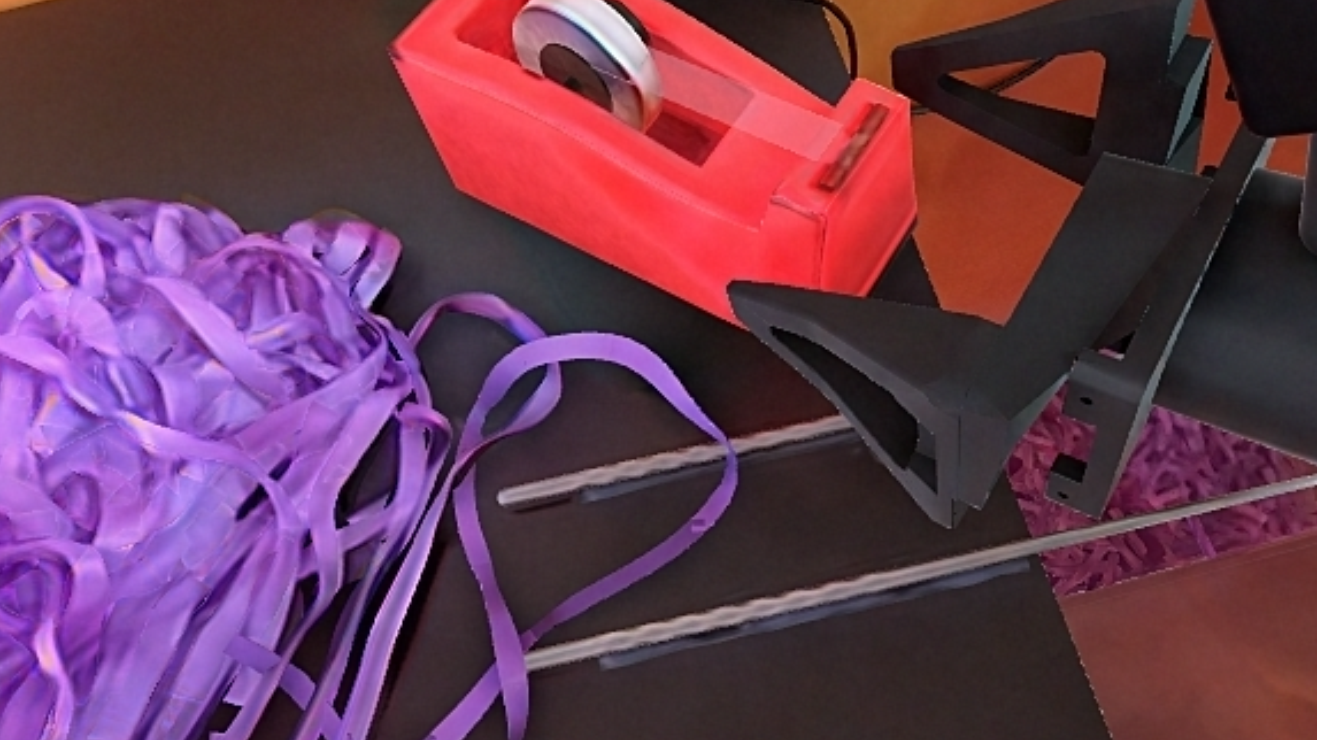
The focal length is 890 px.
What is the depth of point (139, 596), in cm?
24.2
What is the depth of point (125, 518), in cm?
24.1
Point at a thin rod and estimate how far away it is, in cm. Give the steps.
Pixel: (506, 497)
Edge pixels: (501, 505), (728, 454)
Size in pixels = √((728 − 501)² + (505 − 454)²) = 233 px
Real size ≈ 6.9 cm
Depth = focal length × real size / size in pixels = 890 × 6.9 / 233 = 26.4 cm
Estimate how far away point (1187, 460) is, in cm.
84.7
